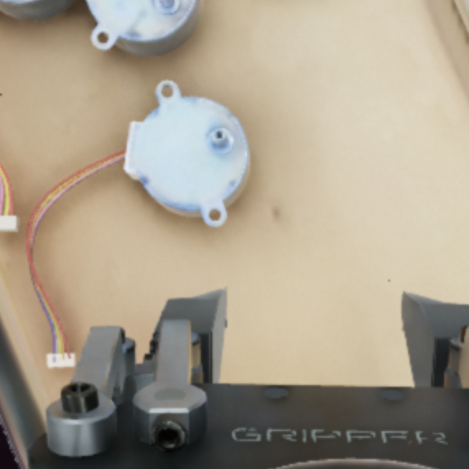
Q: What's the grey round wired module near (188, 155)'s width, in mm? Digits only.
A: 42
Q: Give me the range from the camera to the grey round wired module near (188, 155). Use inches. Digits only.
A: 10.7
